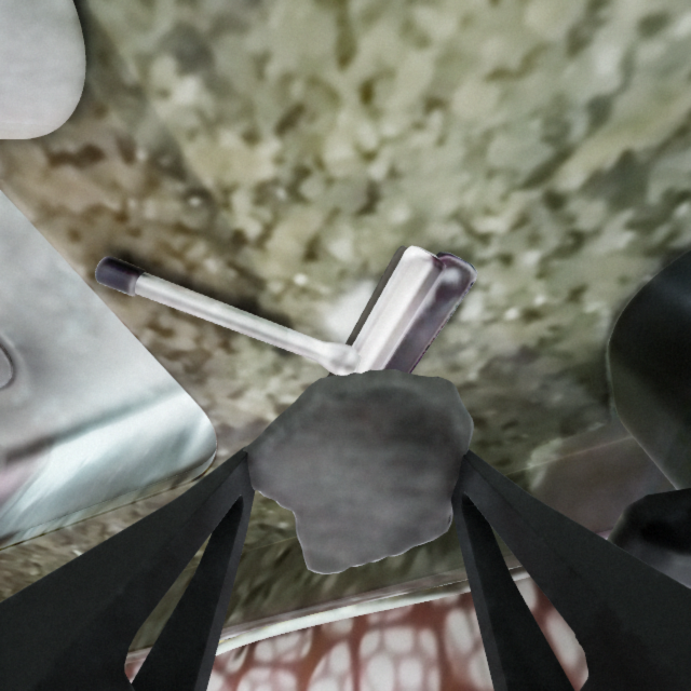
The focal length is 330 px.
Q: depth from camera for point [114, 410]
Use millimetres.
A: 361mm
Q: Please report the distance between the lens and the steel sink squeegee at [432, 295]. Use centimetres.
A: 16.6cm
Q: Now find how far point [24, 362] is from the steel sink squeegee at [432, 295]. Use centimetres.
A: 40.6cm
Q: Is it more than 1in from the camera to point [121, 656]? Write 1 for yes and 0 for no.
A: 1
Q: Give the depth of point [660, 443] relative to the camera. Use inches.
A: 6.8in
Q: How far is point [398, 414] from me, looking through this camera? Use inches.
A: 3.5in
